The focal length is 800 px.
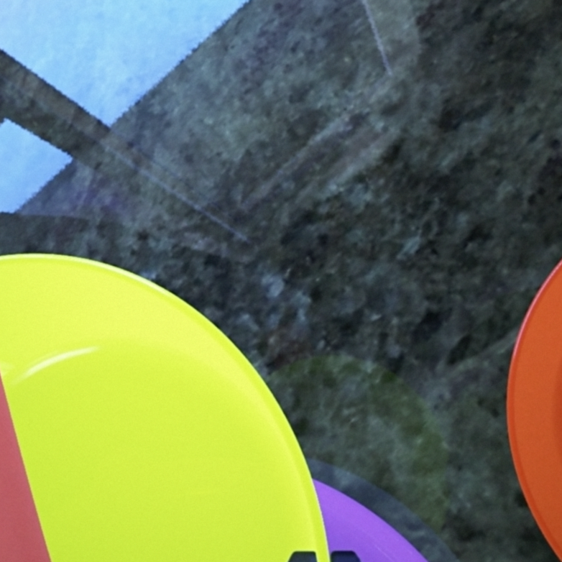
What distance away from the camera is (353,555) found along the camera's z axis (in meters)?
0.13

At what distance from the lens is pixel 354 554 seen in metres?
0.13

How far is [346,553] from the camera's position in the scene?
0.13m

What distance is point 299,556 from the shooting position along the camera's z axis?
0.13 metres

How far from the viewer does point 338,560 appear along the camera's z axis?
0.420 ft

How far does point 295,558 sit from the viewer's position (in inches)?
5.07
